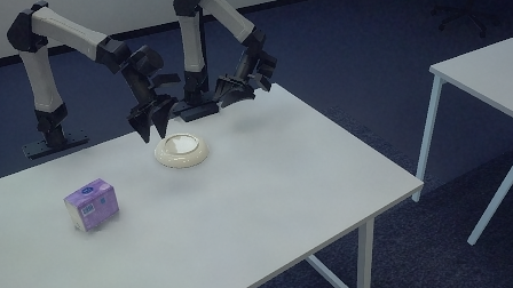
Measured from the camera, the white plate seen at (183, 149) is 159 centimeters away.
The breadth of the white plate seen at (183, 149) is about 18 centimeters.
